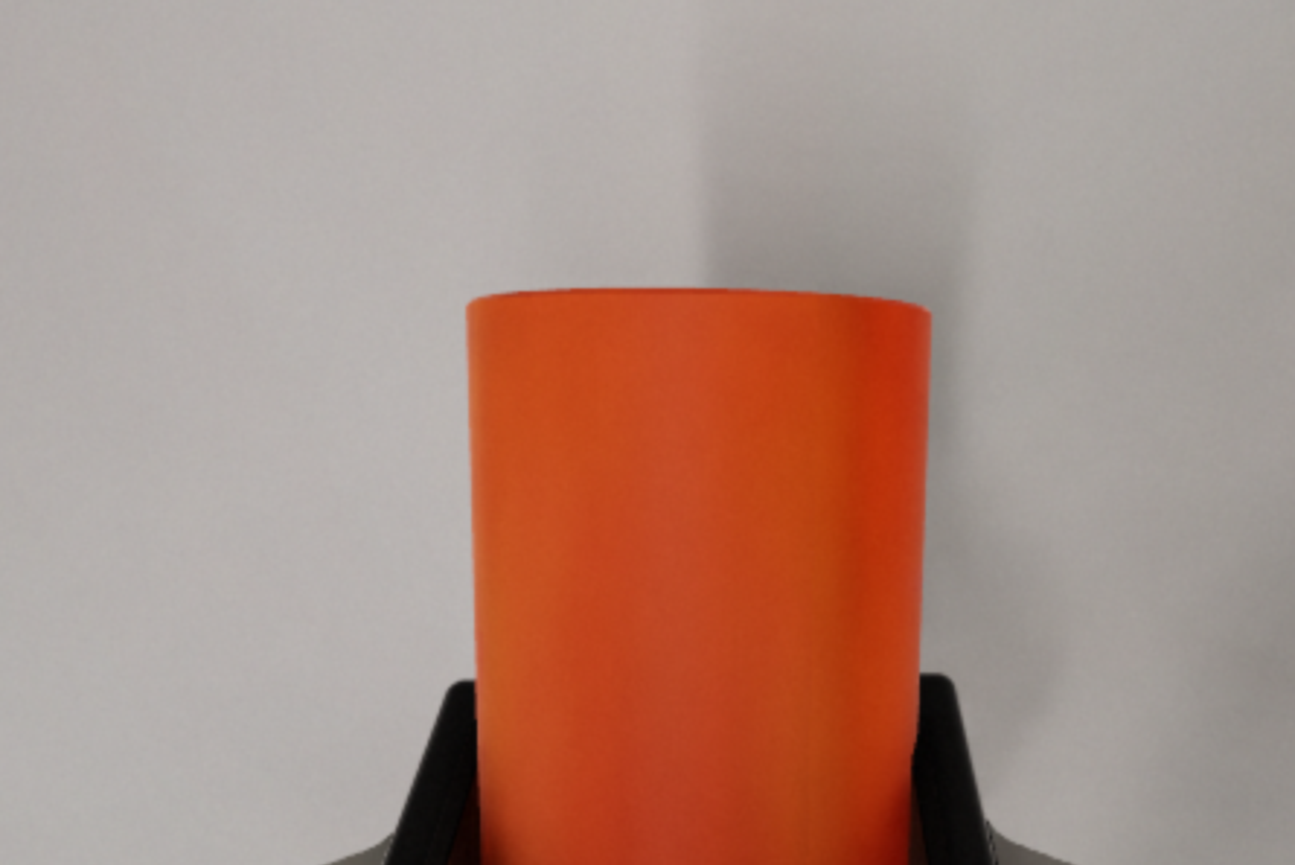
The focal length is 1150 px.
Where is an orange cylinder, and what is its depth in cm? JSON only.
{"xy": [647, 464], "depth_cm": 9.4}
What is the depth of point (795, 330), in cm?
9.3
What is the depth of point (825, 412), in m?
0.10
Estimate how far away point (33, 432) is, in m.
0.23
